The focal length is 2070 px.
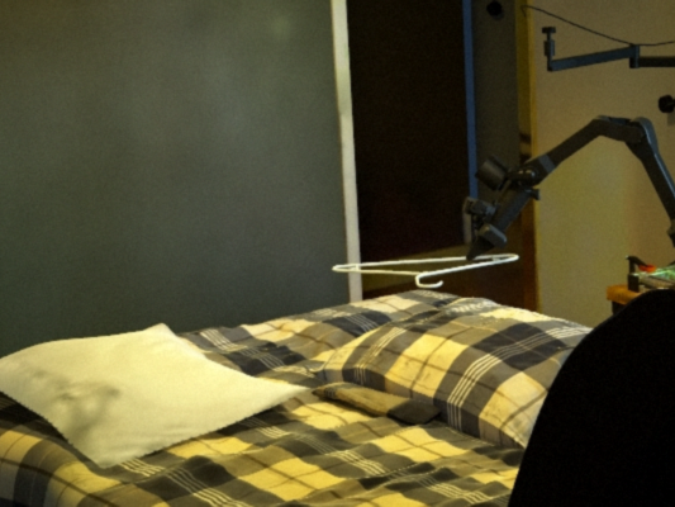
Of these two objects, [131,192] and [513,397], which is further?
[131,192]

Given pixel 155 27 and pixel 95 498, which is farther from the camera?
pixel 155 27

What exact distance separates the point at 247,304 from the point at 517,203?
1798 mm

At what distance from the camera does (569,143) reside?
14.949 feet

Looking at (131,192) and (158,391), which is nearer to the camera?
(158,391)

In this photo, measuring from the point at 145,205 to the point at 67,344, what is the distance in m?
1.62

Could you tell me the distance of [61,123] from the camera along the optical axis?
5810 millimetres

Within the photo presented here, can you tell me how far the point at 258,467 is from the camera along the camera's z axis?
385.6 cm

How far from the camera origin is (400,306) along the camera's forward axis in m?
5.02

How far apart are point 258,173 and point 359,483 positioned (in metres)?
2.57

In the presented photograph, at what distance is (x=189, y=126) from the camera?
605.0 cm

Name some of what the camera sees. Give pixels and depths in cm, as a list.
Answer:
- plaid pillow (459, 380): 410.7 cm
- white pillow (124, 417): 406.5 cm
- white hanger (334, 268): 466.1 cm

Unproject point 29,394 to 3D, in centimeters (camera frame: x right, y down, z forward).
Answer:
(-63.1, 28.9, 424.2)

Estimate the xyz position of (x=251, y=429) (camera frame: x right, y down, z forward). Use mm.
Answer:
(-171, 349, 4114)

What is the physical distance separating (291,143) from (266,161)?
10.3 cm

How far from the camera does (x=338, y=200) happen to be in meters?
6.40

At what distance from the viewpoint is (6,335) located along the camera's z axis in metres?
5.82

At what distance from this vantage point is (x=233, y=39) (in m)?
6.09
